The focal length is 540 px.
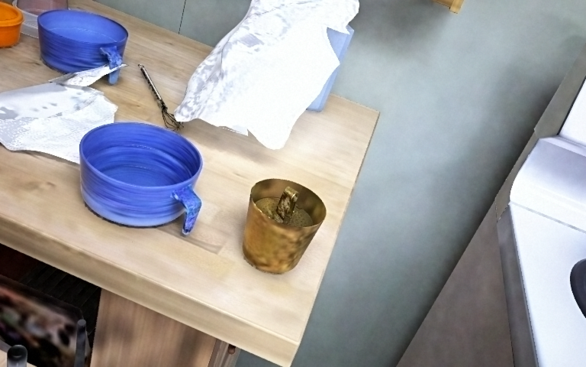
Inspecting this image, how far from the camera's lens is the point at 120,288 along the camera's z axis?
445mm

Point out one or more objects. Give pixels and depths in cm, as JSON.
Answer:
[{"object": "blue cup", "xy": [118, 155], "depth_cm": 53.2}, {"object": "metal whisk", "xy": [155, 92], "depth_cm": 68.8}, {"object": "white bag", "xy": [248, 82], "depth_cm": 60.1}, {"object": "gold container", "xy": [284, 247], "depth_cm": 45.6}]

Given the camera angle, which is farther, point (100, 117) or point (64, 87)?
point (64, 87)

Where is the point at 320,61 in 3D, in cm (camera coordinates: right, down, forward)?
(3.2, -14.2, 63.0)

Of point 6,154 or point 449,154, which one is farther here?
point 449,154

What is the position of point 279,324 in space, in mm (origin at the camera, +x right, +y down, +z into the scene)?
(-11, 113, 433)

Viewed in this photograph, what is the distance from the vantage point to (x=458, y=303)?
0.784 metres

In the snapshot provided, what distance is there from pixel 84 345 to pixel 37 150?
20.3cm

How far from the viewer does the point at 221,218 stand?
0.526 meters

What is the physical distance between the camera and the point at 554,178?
73.5cm

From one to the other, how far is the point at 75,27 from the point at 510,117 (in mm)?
658

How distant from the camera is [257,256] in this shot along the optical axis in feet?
1.543

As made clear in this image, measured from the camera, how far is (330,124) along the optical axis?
783mm

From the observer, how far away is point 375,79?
2.871ft

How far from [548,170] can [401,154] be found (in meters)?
0.252

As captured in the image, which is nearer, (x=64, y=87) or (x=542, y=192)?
(x=64, y=87)

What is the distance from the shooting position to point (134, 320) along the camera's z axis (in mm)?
518

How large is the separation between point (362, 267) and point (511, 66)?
1.508 feet
